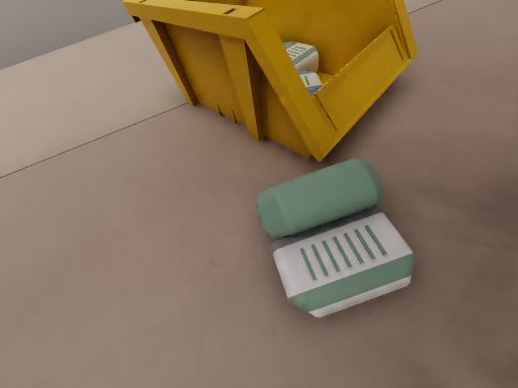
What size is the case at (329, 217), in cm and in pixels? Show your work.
Real span ≈ 5.0 cm
Edge pixels: (313, 171), (360, 303)
Apparent span = √((360 - 313)² + (303 - 171)²) = 140 px
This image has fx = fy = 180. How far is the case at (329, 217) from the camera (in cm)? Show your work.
Depth = focal length · real span / apparent span = 180 · 5.0 / 140 = 6.4 cm
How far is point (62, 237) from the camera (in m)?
0.124
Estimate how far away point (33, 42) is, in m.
0.348
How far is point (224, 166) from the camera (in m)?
0.135
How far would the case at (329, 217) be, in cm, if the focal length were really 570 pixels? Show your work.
Depth = focal length · real span / apparent span = 570 · 5.0 / 140 = 20.4 cm
